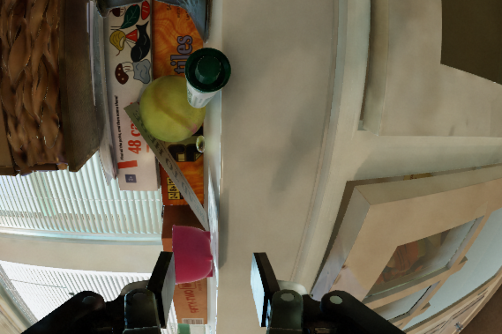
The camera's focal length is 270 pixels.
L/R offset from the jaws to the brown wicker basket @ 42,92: 15 centimeters left.
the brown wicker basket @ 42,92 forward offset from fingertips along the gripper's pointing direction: 7 centimeters.
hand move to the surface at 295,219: 6 centimeters right / 1 centimeter up / 4 centimeters forward.
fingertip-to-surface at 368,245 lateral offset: 13 centimeters right.
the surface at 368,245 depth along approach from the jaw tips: 5 centimeters.
